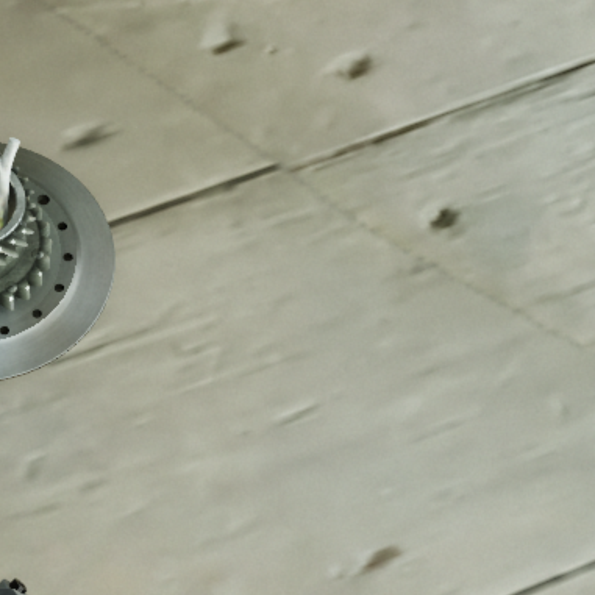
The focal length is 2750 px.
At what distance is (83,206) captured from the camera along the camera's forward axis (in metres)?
1.069

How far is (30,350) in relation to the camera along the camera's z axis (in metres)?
1.033

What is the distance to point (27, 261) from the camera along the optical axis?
1040 mm

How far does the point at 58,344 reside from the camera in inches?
40.79

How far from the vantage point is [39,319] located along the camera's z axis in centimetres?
103.8

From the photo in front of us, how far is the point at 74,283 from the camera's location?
104.8 centimetres

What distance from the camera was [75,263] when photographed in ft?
3.452

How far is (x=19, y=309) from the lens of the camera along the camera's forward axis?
1039 mm
